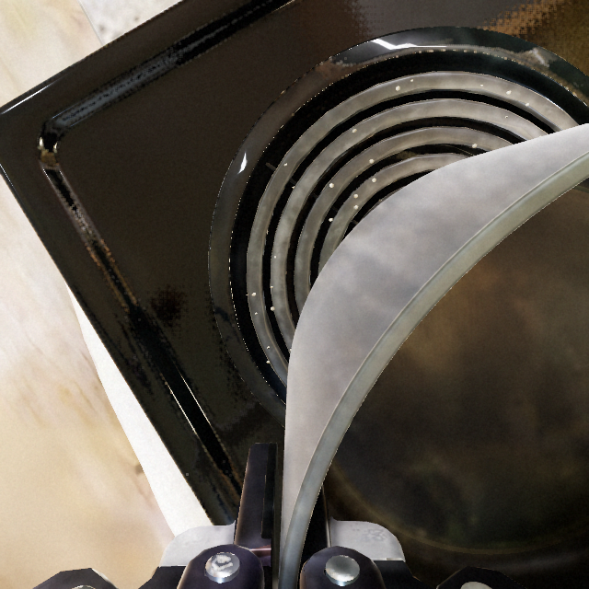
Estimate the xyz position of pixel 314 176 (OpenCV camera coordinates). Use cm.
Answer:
(0.9, -5.7, 22.0)

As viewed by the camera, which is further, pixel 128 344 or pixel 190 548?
pixel 128 344

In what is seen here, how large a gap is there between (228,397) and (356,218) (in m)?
0.127

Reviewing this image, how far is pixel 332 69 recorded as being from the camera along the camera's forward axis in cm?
22.0

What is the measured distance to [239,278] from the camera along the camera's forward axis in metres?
0.247

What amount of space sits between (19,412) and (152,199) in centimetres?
126.5

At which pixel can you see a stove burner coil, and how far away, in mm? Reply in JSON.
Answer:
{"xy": [267, 204], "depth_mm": 223}

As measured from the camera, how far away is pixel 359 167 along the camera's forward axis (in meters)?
0.219

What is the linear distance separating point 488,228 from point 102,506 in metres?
1.484

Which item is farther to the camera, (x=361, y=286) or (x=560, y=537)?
(x=560, y=537)

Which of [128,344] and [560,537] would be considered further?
[128,344]

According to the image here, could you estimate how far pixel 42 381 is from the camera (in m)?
1.225

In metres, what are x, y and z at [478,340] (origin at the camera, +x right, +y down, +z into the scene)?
(0.071, 0.018, 0.177)

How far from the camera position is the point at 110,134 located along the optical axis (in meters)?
0.232

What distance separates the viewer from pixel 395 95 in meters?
0.213

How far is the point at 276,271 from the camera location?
22.9cm

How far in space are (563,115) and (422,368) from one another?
13.8 cm

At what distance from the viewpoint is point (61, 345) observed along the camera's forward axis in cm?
120.5
